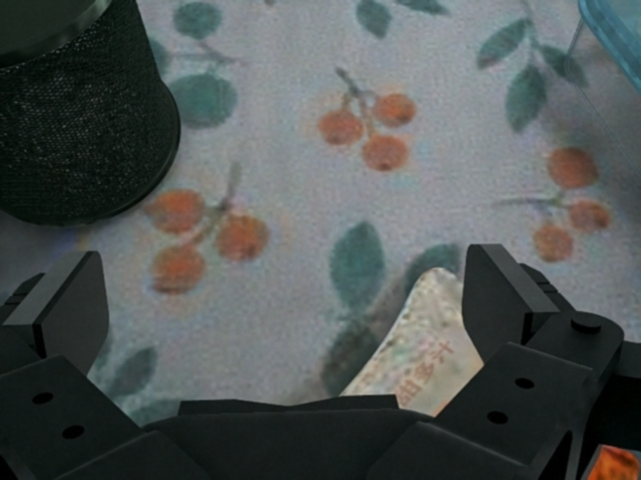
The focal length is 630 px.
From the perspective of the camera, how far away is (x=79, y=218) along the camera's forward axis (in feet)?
0.817

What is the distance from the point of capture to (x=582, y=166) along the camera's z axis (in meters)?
0.278

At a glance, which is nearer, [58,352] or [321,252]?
[58,352]

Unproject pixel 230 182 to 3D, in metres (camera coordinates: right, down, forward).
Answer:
(-0.038, -0.024, 0.265)

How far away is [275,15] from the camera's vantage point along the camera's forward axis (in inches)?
11.96

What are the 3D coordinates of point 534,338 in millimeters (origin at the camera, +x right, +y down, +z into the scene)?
(35, 16, 103)

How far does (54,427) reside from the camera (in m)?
0.073

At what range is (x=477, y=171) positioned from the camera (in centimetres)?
27.4

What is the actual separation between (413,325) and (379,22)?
0.158 m

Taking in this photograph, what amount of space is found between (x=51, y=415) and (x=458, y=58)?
0.875 ft

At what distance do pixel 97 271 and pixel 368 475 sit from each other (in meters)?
0.098

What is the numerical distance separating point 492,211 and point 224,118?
0.123 meters

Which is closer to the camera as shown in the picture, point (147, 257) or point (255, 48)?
point (147, 257)

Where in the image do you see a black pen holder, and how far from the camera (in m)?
(25, 44), 0.166 m

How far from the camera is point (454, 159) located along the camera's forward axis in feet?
0.905

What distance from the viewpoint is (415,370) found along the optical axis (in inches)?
8.47

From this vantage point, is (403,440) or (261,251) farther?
(261,251)

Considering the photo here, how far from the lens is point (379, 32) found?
0.994 feet
